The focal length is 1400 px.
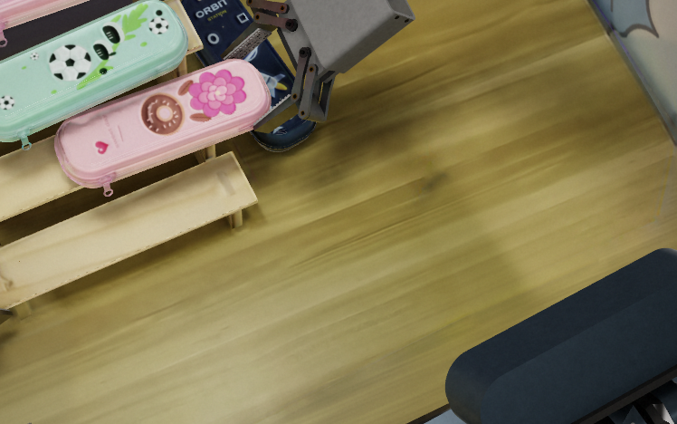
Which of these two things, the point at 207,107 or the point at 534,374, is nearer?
the point at 534,374

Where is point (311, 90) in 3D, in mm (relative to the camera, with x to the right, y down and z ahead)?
(-26, -119, 1361)

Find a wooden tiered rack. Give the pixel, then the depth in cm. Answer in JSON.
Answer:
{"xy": [74, 241], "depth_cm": 143.9}

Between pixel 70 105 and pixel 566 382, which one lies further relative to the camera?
pixel 70 105

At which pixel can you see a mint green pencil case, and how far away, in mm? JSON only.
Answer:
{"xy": [116, 56], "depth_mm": 1343}

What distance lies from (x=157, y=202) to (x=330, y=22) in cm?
27.6

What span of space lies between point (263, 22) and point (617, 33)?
469mm

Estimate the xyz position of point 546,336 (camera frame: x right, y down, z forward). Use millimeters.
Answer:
(103, 62, 695)

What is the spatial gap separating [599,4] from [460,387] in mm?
1043

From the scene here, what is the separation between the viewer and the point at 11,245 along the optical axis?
1.43 meters

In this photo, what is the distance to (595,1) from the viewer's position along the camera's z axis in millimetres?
1657

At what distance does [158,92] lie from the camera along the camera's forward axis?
1.40m

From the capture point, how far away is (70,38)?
4.424ft

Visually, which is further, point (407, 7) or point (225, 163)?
point (225, 163)

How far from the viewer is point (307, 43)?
1373 mm

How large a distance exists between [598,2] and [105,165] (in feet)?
2.10

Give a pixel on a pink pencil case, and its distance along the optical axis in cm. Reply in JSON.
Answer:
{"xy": [197, 104], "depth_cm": 139.4}

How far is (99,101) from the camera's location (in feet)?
4.46

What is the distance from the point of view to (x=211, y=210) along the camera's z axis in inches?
57.52

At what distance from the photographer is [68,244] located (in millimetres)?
1437
